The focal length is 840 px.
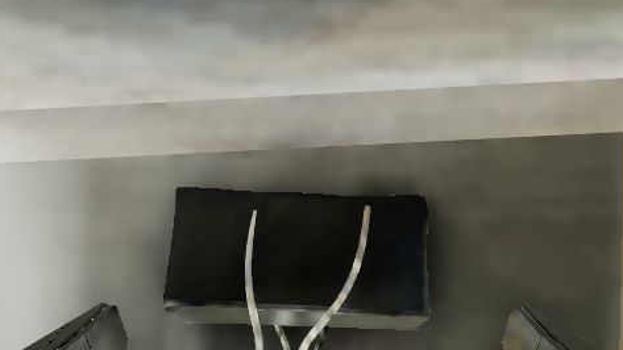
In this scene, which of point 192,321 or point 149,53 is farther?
point 192,321

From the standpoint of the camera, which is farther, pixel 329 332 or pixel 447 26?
pixel 329 332

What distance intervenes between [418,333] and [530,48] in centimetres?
10.8

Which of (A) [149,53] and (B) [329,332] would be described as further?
(B) [329,332]

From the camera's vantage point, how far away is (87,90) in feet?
0.317

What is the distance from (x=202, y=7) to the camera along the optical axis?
56 millimetres

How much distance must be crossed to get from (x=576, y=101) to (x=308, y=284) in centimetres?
5.8

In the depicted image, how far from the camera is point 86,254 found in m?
0.178

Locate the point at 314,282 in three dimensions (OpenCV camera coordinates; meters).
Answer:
(0.001, 0.020, 0.159)

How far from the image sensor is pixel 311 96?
0.132 m

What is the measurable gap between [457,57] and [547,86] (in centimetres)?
5.2

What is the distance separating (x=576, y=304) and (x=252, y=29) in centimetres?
13.4

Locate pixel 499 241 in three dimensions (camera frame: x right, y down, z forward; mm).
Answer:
(39, 14, 176)

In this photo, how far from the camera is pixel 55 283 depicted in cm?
17.9

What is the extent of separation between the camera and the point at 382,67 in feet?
0.297

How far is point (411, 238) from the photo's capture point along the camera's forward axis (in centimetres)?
16.6

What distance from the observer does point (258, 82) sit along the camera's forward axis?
9.8cm
